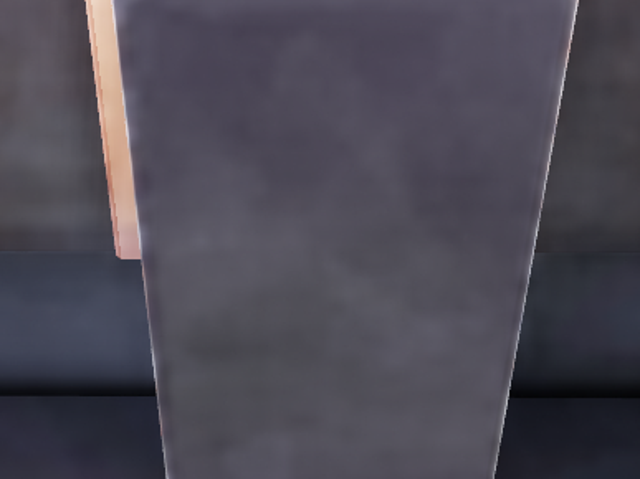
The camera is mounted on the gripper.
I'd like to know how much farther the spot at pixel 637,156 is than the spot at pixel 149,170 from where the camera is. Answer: around 45 mm
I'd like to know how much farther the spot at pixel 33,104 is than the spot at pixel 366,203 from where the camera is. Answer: around 34 mm
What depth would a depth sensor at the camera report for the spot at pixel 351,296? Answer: around 115 mm
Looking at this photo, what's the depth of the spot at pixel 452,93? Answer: around 99 mm
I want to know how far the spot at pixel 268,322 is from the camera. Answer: around 117 mm
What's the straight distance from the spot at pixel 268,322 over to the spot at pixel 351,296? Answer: around 8 mm
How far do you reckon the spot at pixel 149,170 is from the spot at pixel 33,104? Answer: around 43 mm
